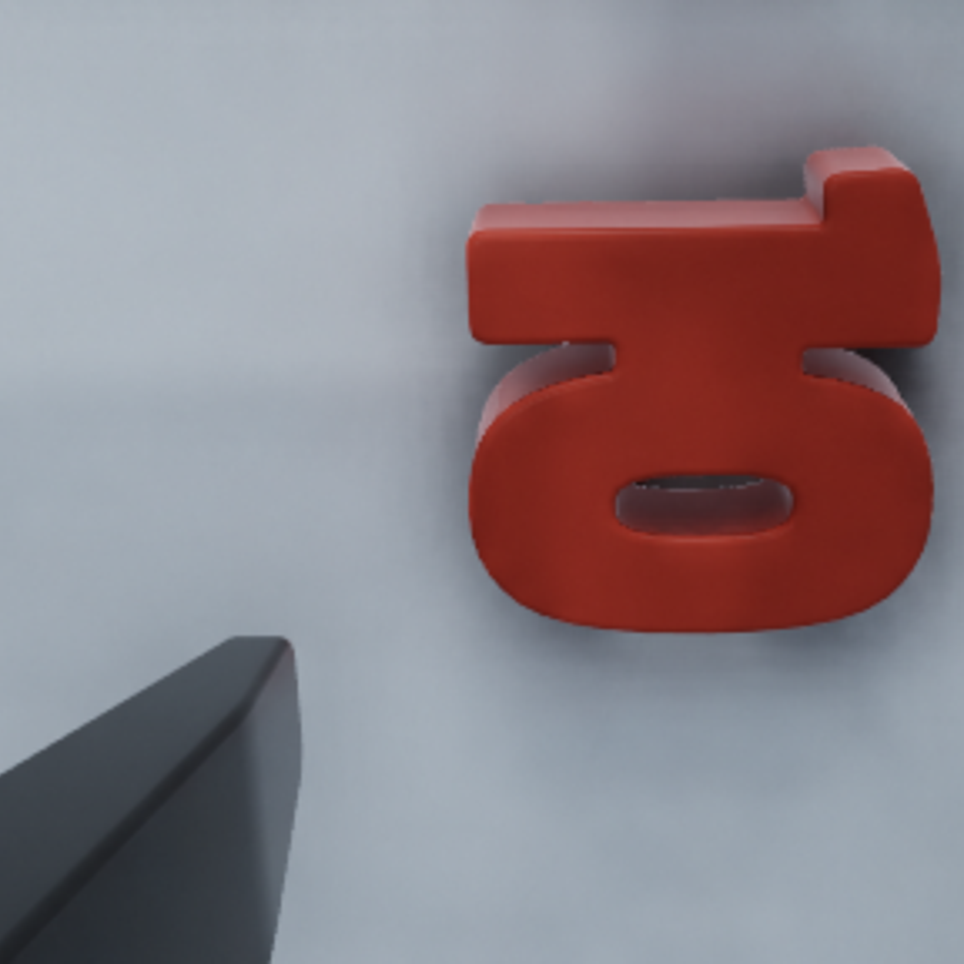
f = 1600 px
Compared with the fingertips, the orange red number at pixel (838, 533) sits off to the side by 1.1 centimeters to the right.
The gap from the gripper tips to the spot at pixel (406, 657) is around 4.8 centimeters.
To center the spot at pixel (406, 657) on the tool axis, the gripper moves 2.6 centimeters to the left and 1.6 centimeters down.
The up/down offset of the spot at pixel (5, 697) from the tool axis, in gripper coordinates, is 2.0 centimeters down.
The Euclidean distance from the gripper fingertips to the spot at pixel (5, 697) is 7.6 centimeters.
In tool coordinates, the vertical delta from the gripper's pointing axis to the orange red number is 0.2 centimeters up.
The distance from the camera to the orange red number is 13.2 centimeters.
